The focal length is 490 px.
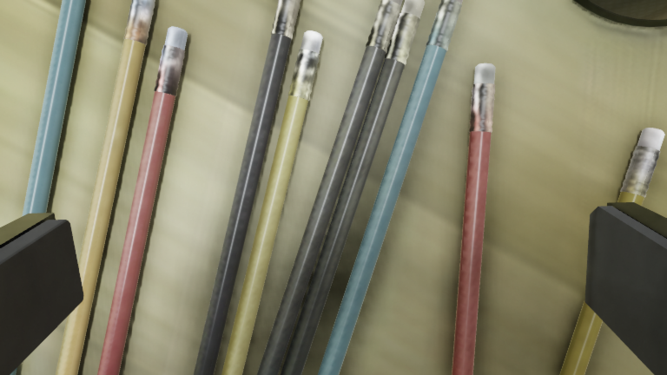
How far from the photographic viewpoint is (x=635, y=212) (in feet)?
0.232

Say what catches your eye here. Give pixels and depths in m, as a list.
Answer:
- dark grey pencil (322,213): 0.165 m
- blue pencil (420,86): 0.163 m
- yellow pencil (294,107): 0.164 m
- red pencil (475,199): 0.163 m

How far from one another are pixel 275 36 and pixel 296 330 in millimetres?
101

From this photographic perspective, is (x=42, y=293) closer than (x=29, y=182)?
Yes

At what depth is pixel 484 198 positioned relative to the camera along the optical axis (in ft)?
0.537

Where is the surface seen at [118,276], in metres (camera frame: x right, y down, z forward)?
(-0.075, 0.031, 0.169)

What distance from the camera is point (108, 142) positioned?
0.167m

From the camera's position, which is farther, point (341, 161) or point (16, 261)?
point (341, 161)

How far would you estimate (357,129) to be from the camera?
165 millimetres

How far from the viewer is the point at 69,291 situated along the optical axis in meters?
0.075

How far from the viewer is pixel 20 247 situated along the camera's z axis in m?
0.064

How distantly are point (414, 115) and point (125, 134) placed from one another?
10.1cm

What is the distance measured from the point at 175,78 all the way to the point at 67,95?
40 millimetres

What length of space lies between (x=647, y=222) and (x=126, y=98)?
157mm

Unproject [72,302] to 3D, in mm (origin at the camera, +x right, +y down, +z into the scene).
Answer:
(-41, 18, 76)

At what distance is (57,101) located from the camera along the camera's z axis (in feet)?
0.553

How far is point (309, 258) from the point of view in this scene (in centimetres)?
16.6
